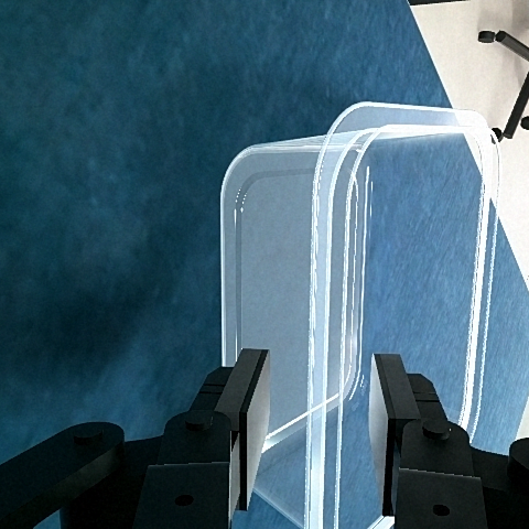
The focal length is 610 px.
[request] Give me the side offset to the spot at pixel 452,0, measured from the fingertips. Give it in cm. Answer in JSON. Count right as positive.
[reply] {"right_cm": 8.4}
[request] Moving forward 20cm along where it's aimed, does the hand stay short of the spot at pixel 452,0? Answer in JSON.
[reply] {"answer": true}
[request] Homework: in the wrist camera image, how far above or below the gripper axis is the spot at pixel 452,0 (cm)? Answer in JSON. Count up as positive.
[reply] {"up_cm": 14.4}
